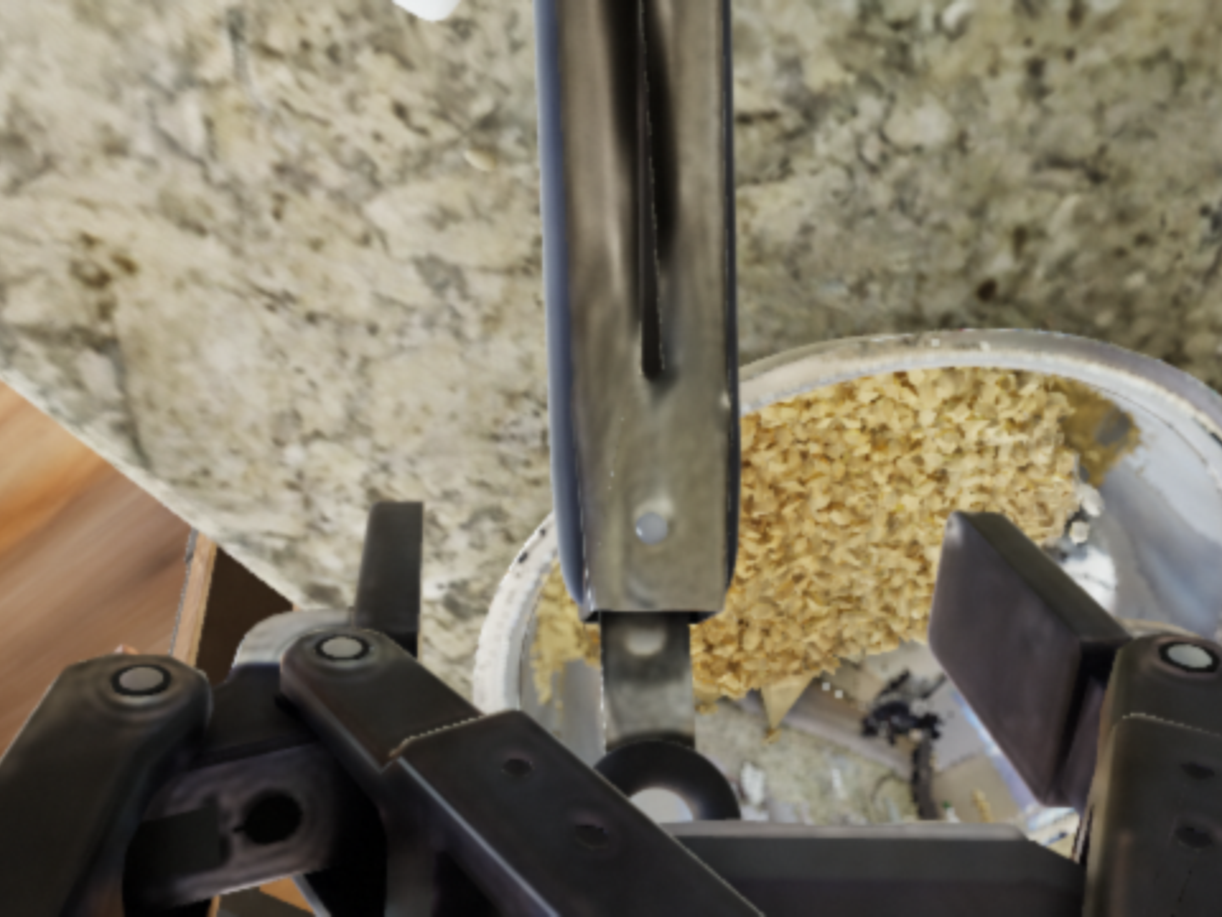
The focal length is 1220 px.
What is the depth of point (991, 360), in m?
0.298
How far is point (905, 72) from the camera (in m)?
0.325
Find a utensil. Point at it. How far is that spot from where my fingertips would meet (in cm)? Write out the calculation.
Where the fingertips would meet: pixel (673, 542), depth ≈ 17.1 cm
Utensil: pixel (673, 225), depth ≈ 18.0 cm
Forward = object depth − fingertip depth = 18.0 − 17.1 = 0.9 cm
Right of the fingertips ≈ 0.1 cm
Down from the fingertips ≈ -4.6 cm
Total distance = √(forward² + right² + down²) = √(0.9² + 0.1² + (-4.6)²) = 4.7 cm
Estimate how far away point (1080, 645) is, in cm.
12.9
